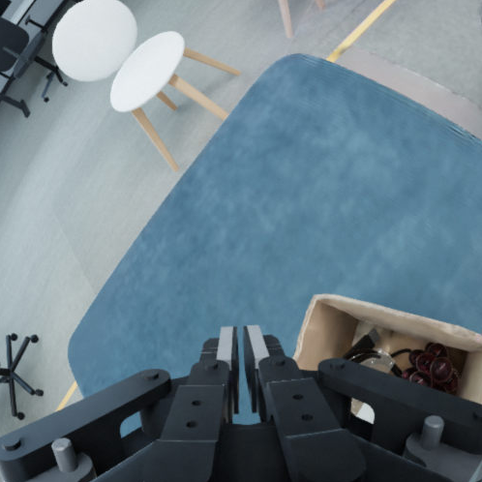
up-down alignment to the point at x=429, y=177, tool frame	Up by 101 mm
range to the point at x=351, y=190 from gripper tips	330 mm
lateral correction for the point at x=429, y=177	Right
